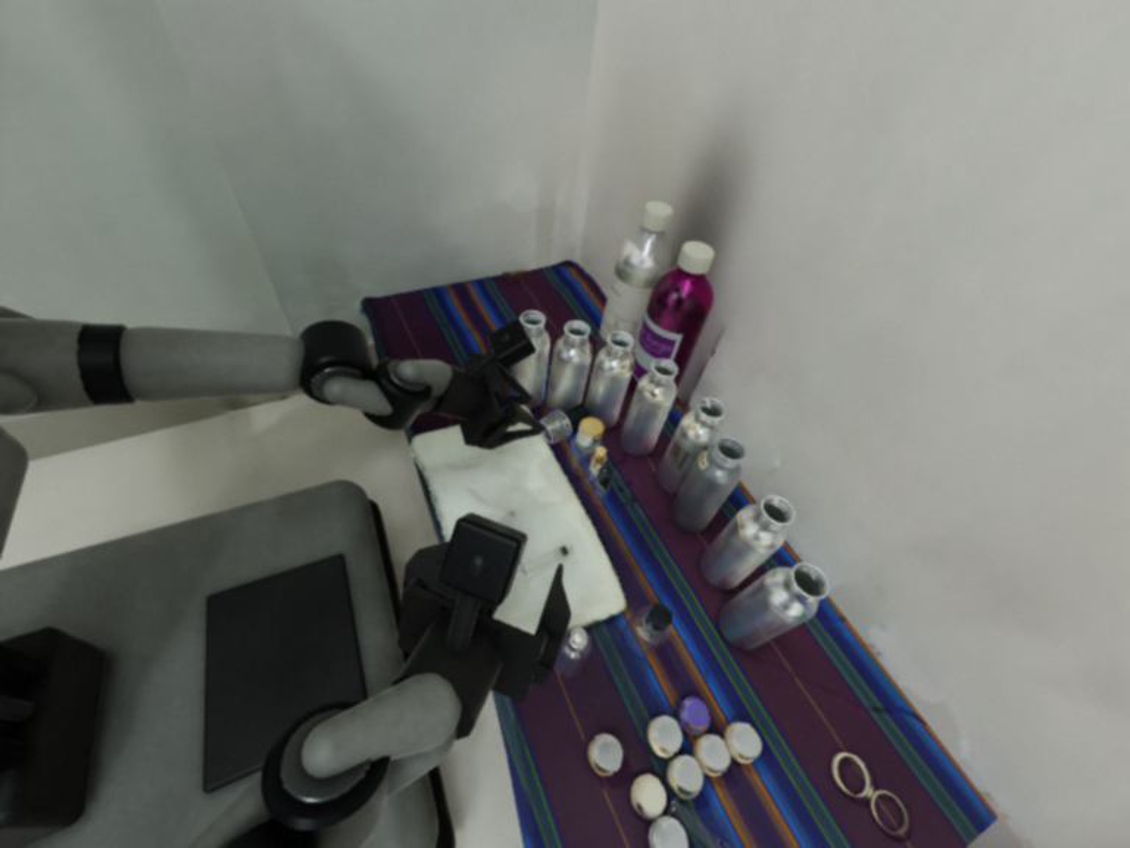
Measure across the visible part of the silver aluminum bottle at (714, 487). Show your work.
Real size ~ 5.2 cm
Opposite edges: (690, 472), (728, 497)
Size in the image = sqrt((728 - 690)**2 + (497 - 472)**2) = 45 px
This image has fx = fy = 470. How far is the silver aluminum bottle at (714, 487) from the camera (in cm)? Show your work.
Depth = focal length * real size / size in the image = 470 * 5.2 / 45 = 54.3 cm
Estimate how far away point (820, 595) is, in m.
0.434
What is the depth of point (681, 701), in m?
0.488
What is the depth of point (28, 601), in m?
0.528
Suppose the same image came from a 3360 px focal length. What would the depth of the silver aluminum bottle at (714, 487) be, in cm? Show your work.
Depth = focal length * real size / size in the image = 3360 * 5.2 / 45 = 388.3 cm
